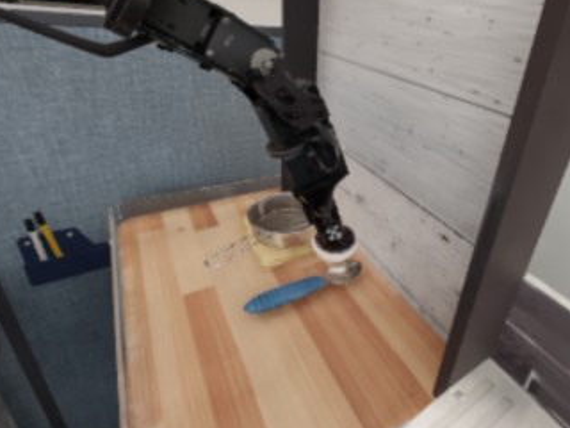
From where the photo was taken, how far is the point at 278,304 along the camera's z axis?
1.227 ft

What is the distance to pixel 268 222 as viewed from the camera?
0.496 m

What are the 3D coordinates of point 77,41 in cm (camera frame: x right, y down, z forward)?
(-10.4, -10.1, 21.2)

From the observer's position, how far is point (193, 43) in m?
0.209

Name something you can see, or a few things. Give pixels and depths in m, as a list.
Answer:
- yellow folded cloth [273,259]: 0.433 m
- silver metal vessel [282,218]: 0.501 m
- spoon [291,293]: 0.380 m

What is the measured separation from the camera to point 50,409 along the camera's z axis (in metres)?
0.700

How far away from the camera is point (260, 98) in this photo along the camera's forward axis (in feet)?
0.854

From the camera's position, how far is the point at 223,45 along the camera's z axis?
21.0cm

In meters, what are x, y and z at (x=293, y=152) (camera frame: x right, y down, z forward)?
(0.016, -0.052, 0.258)

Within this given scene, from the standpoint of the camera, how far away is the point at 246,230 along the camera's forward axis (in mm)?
488

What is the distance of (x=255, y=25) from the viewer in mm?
462
